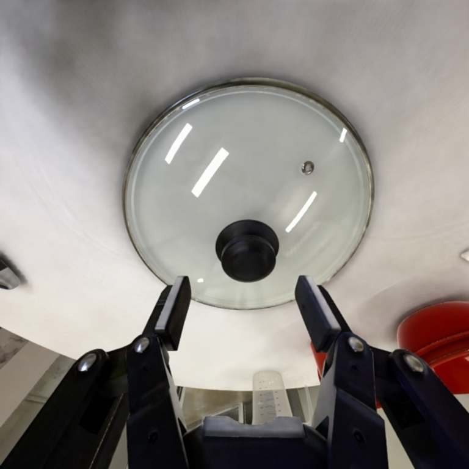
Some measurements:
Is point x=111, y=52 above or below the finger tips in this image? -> Point x=111, y=52 appears above the finger tips in the image.
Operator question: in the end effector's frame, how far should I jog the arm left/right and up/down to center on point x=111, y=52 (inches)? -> The gripper should go 3.5 inches left and 5.4 inches up.
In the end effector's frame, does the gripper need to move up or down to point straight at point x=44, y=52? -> To aim directly at point x=44, y=52, the end effector must shift, in its own frame, up.
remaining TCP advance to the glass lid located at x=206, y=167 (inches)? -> Still 1.8 inches.
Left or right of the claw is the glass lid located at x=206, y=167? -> Easy: left.
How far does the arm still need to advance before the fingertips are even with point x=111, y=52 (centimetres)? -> About 7.2 centimetres.
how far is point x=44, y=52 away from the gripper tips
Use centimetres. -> 20.6 centimetres from the fingertips.
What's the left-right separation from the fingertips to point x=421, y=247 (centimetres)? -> Looks like 21.3 centimetres right.
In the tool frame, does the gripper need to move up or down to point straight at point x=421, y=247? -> It's down in the gripper's frame.
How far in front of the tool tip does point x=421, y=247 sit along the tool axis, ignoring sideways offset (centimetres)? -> Point x=421, y=247: 6.9 centimetres.
